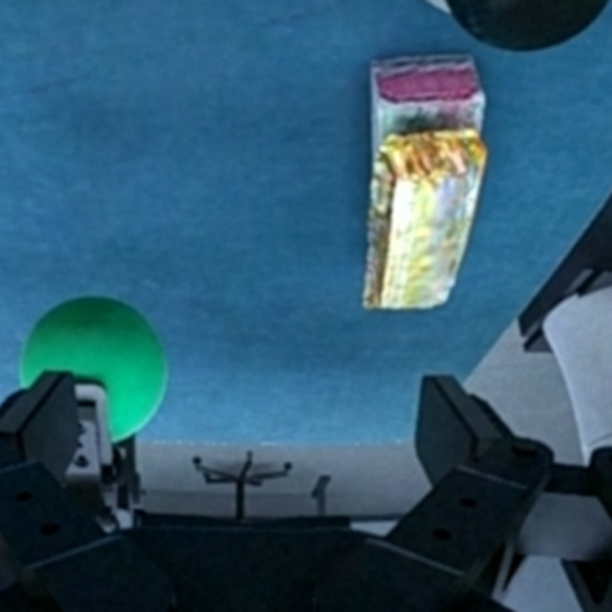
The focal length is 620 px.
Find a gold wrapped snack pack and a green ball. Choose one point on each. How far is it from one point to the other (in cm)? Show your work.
Gold wrapped snack pack: at (429, 204), depth ≈ 33.5 cm
Green ball: at (76, 333), depth ≈ 23.2 cm
Offset across the image ≈ 18.4 cm
Depth offset = 33.5 - 23.2 = 10.3 cm
Distance = √(offset across the image² + depth offset²) = √(18.4² + 10.3²) = 21.1 cm
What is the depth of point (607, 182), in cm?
40.1
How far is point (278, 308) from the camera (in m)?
0.58
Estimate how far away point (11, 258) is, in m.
0.51
